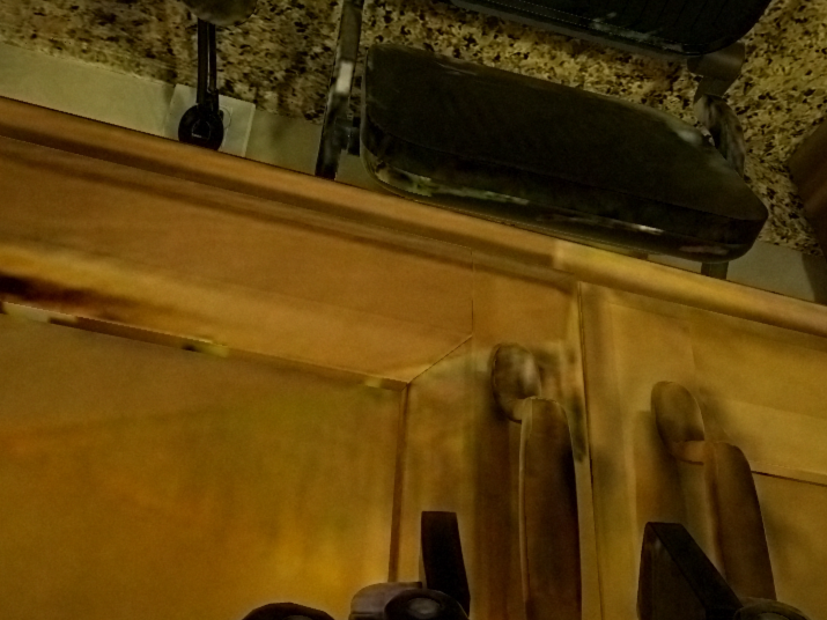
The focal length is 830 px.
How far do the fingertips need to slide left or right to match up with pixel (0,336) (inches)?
5.3in to the left
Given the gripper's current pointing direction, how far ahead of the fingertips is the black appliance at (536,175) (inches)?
14.9in
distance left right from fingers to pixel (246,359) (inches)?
2.9in to the left
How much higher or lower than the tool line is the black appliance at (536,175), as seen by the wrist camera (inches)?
2.9in up
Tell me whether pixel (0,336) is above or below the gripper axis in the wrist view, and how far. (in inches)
1.4in up
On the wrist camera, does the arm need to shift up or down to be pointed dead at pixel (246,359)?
up
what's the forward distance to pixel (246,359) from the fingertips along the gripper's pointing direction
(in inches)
2.8in
